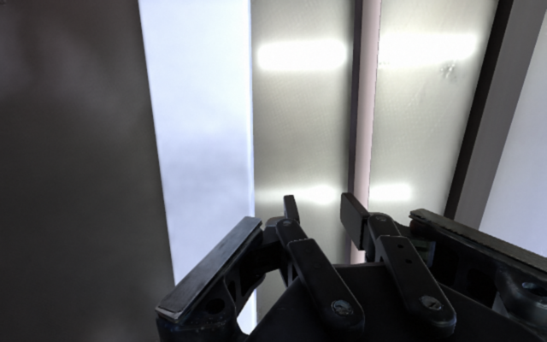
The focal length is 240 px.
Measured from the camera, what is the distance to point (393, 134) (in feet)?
0.690

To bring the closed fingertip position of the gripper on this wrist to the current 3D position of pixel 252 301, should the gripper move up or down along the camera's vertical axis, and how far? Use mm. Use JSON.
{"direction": "down", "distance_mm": 101}

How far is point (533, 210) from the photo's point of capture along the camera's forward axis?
0.230 meters

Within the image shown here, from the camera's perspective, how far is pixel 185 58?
0.172m

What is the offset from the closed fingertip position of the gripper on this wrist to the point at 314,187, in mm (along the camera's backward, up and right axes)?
(-56, 9, 8)

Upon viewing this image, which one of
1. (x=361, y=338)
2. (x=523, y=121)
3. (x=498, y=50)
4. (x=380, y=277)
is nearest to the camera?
(x=361, y=338)

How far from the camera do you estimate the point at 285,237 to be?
10.8 cm

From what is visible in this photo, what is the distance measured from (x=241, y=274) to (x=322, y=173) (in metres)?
0.133

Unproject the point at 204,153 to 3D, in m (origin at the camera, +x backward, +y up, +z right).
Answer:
(-0.191, 0.014, -0.055)

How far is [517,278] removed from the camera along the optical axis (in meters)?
0.079

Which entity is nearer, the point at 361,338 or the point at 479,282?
the point at 361,338

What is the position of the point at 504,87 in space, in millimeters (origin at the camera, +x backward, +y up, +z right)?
(-186, 65, 179)

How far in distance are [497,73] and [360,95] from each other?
4.17 inches

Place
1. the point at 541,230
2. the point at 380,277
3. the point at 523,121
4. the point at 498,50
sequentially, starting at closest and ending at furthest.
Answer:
the point at 380,277
the point at 498,50
the point at 523,121
the point at 541,230

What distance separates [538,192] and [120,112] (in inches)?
15.26

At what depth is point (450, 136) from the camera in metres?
0.210

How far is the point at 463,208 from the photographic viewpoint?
0.214m

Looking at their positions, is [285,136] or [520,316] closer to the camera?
[520,316]

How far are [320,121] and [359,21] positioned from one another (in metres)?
0.077

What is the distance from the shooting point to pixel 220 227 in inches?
8.21

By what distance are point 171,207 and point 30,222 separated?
0.514 ft

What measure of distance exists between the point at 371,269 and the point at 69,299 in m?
0.327

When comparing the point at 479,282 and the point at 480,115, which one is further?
the point at 480,115

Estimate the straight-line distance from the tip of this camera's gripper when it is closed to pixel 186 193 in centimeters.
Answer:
10.8

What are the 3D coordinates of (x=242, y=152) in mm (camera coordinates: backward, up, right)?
(-190, 15, -25)

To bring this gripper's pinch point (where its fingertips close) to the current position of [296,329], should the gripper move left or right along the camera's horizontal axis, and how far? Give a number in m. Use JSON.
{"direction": "left", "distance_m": 0.024}

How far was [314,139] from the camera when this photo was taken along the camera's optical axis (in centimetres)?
21.2
